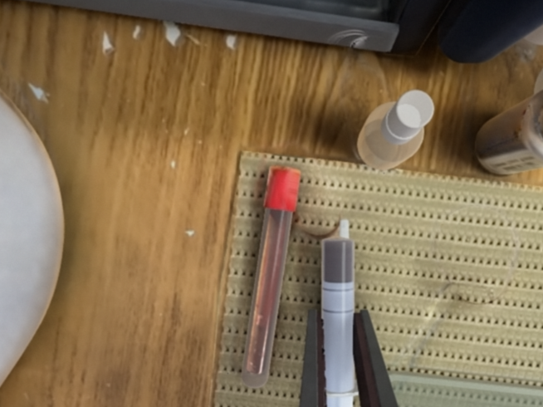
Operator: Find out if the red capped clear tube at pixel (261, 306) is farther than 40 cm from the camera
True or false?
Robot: False
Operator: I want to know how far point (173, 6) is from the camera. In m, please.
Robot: 0.175 m
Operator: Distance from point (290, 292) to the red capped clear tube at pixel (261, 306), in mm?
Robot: 20 mm
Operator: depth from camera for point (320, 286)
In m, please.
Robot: 0.187 m
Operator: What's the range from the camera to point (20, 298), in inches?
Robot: 6.0 in
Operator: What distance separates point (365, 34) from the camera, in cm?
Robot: 16.6 cm
